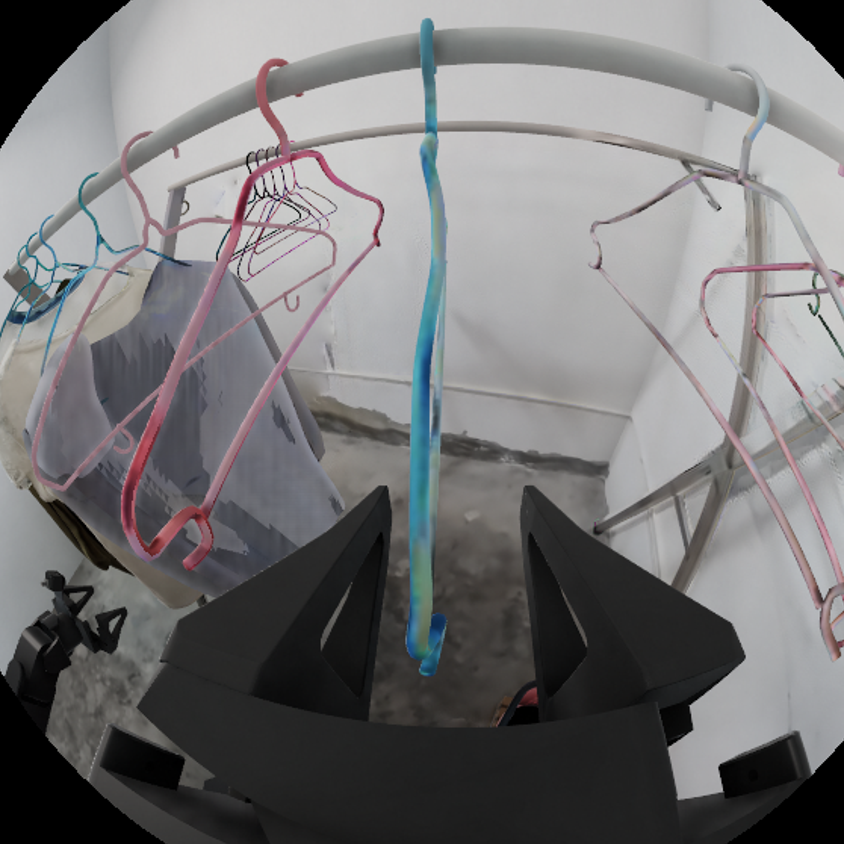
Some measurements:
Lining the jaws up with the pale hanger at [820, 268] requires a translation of 14cm to the right and 9cm up.
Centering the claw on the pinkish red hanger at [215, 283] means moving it 10cm to the left and 7cm up.
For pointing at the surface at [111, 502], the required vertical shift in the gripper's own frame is down.
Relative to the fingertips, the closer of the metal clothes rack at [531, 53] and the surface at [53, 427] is the metal clothes rack at [531, 53].
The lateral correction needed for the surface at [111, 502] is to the left.
